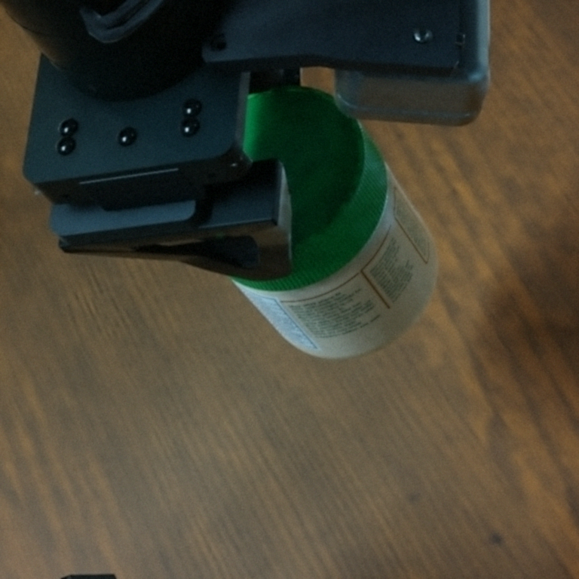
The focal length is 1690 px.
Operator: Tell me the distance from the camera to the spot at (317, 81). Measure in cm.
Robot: The camera is 82.1 centimetres from the spot at (317, 81).
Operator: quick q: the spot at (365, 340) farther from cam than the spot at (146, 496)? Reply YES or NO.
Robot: NO
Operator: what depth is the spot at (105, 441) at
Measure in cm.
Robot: 73.4 centimetres or so.
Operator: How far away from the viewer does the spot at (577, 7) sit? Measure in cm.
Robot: 81.7 centimetres or so.
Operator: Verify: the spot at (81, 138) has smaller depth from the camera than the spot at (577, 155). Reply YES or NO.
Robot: YES
